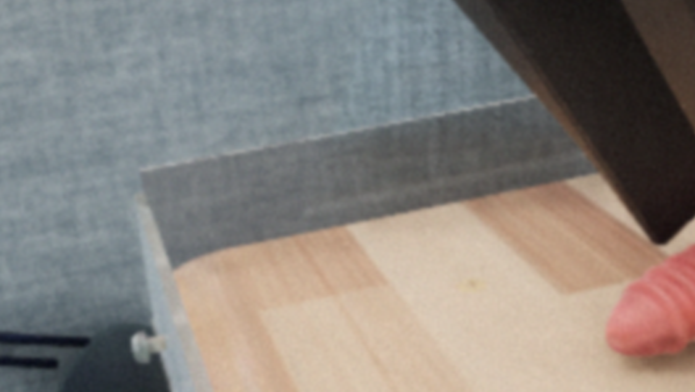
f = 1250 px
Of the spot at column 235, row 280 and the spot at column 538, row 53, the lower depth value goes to the spot at column 538, row 53.
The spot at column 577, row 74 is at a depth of 23 cm.
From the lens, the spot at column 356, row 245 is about 31 cm away.
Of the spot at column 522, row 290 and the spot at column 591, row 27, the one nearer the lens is the spot at column 591, row 27.
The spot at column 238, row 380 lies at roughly 25 cm from the camera.
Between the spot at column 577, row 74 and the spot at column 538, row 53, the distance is 1 cm.
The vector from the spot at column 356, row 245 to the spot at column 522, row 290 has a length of 5 cm.
